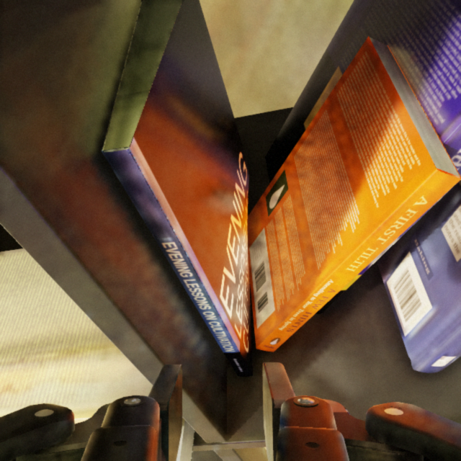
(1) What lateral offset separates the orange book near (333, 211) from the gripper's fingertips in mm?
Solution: 71 mm right
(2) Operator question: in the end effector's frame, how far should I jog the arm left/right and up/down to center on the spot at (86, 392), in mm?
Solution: 100 mm left, 59 mm down
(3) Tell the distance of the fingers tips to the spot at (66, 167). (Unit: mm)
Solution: About 95 mm
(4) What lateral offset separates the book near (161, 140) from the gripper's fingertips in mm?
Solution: 30 mm left
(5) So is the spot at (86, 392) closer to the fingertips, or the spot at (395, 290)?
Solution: The spot at (86, 392)
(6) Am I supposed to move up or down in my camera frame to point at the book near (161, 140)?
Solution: Up
